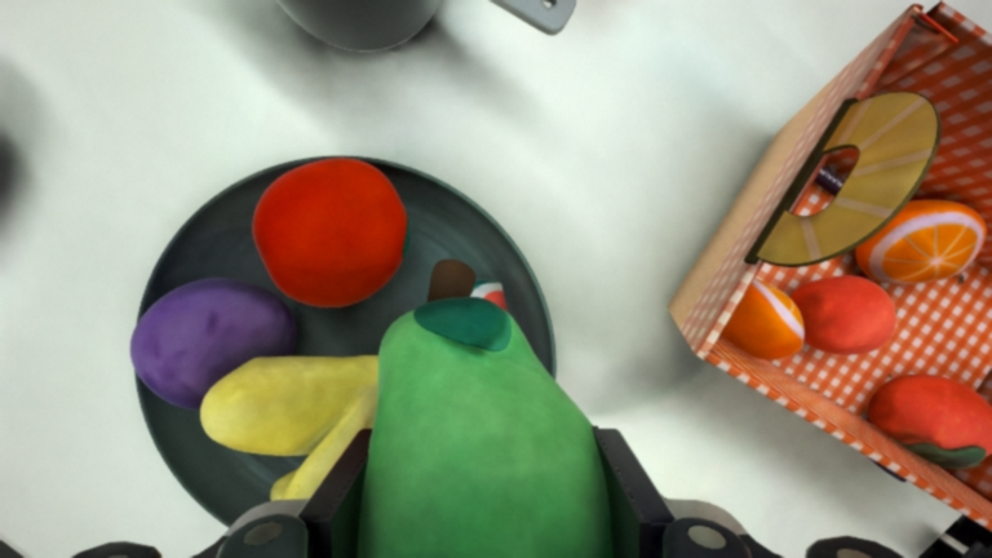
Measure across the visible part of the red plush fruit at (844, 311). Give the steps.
True size ≈ 4.6 cm
Edge pixels: (836, 276), (855, 353)
Size in the image = sqrt((855 - 836)^2 + (353 - 276)^2) = 79 px
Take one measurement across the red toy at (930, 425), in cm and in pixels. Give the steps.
True size ≈ 5.4 cm
Edge pixels: (915, 453), (956, 381)
Size in the image = sqrt((956 - 915)^2 + (453 - 381)^2) = 83 px
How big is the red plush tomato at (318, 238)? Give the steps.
True size ≈ 7.3 cm
Edge pixels: (264, 266), (400, 198)
Size in the image = sqrt((400 - 264)^2 + (266 - 198)^2) = 152 px
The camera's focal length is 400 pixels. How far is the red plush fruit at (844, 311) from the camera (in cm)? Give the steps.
Depth = focal length * true size / size in the image = 400 * 4.6 / 79 = 23.3 cm
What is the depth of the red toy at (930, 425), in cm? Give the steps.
Depth = focal length * true size / size in the image = 400 * 5.4 / 83 = 26.0 cm
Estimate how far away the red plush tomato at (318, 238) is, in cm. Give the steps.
Depth = focal length * true size / size in the image = 400 * 7.3 / 152 = 19.2 cm
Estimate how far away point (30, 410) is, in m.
0.274
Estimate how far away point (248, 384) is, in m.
0.189
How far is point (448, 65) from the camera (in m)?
0.260
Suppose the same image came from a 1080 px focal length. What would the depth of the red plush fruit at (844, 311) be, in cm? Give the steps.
Depth = focal length * true size / size in the image = 1080 * 4.6 / 79 = 62.9 cm
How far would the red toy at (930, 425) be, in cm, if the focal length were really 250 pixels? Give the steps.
Depth = focal length * true size / size in the image = 250 * 5.4 / 83 = 16.3 cm
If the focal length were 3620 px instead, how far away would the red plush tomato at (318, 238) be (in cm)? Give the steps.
Depth = focal length * true size / size in the image = 3620 * 7.3 / 152 = 173.9 cm
